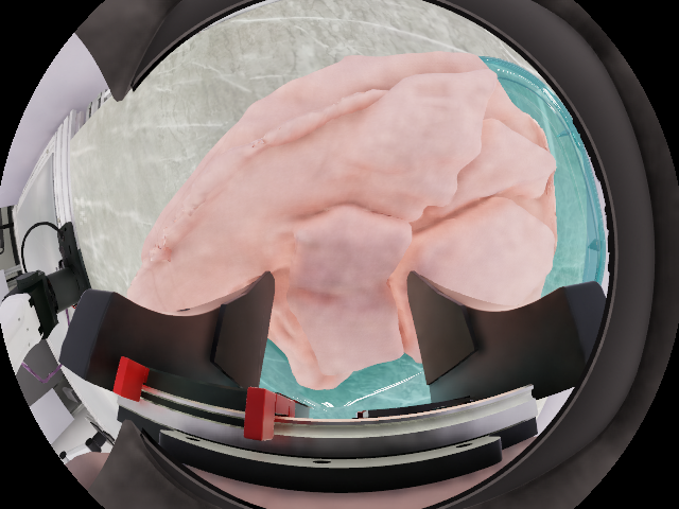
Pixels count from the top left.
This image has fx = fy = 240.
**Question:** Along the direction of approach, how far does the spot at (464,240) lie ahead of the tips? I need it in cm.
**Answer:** Approx. 1.3 cm.

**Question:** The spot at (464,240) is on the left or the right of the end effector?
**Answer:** Right.

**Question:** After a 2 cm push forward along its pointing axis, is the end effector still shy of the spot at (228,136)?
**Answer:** Yes.

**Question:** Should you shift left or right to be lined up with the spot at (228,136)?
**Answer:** Left.

